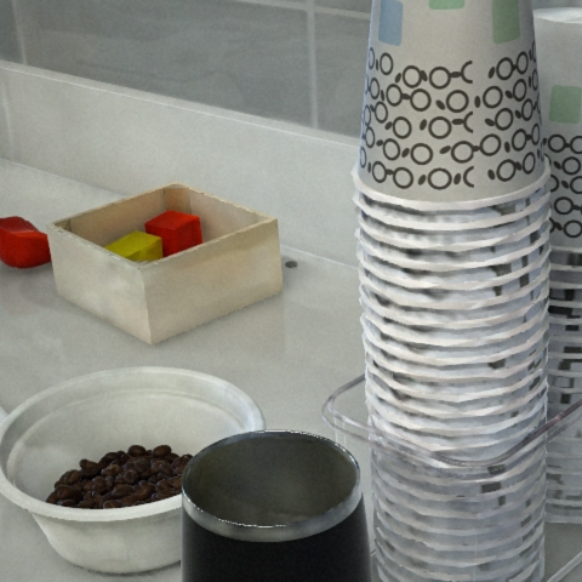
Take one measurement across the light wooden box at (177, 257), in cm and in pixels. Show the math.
Real size: about 18.4 cm
Edges: (62, 296), (277, 225)
Size in the image = sqrt((277 - 62)^2 + (296 - 225)^2) = 226 px
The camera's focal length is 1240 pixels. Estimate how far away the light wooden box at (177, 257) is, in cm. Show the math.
Depth = focal length * real size / size in the image = 1240 * 18.4 / 226 = 101.0 cm
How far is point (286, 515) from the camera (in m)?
0.599
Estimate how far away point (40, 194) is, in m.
1.233
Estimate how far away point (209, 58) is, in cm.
109.1
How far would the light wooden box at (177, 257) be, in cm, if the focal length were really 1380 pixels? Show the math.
Depth = focal length * real size / size in the image = 1380 * 18.4 / 226 = 112.4 cm
